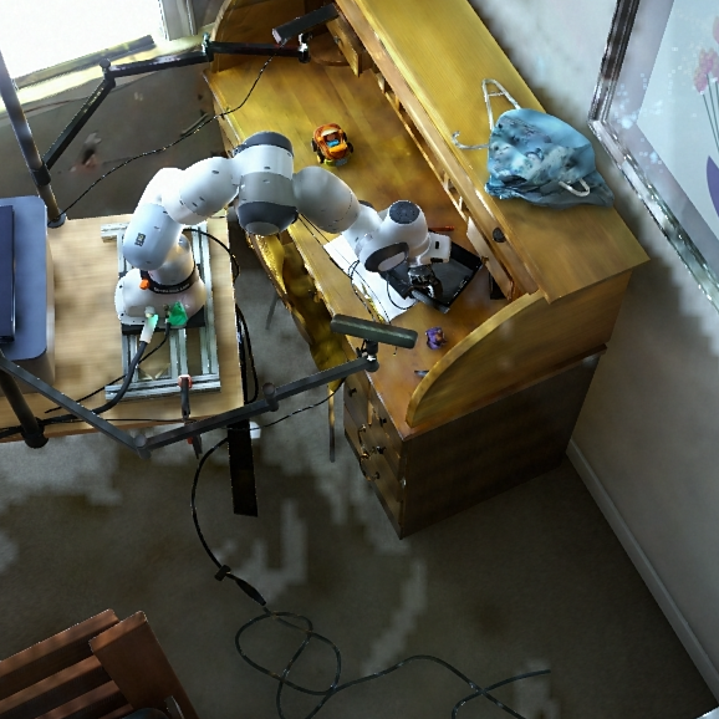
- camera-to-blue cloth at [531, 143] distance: 2.64 meters.
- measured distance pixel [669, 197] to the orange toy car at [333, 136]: 1.07 meters.
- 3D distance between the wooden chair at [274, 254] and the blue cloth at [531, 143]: 1.02 meters.
